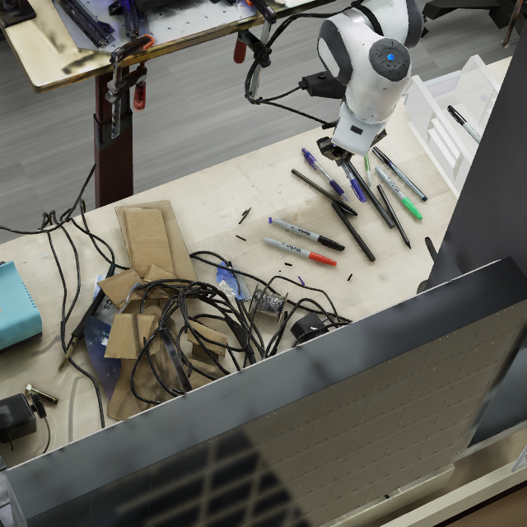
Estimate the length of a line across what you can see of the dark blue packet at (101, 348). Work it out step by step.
Actual span ≈ 13.0 cm
Endpoints: (92, 317), (114, 389)
Span in pixels = √((114 - 92)² + (389 - 317)²) = 75 px
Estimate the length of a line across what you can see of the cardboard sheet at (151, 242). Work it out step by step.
Actual span ≈ 6.4 cm
Endpoints: (131, 246), (167, 239)
Span in pixels = √((167 - 131)² + (246 - 239)²) = 37 px
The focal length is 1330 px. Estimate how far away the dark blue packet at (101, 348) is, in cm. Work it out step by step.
Distance = focal length · actual span / span in pixels = 1330 · 13.0 / 75 = 230.5 cm
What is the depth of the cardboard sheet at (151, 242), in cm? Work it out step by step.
Distance = focal length · actual span / span in pixels = 1330 · 6.4 / 37 = 230.1 cm
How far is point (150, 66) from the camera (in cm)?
376.0
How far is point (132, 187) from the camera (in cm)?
307.0
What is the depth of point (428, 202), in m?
2.449
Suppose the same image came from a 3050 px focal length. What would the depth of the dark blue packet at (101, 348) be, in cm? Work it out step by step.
Distance = focal length · actual span / span in pixels = 3050 · 13.0 / 75 = 528.7 cm
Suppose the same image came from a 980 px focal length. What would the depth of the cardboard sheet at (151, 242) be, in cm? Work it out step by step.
Distance = focal length · actual span / span in pixels = 980 · 6.4 / 37 = 169.5 cm
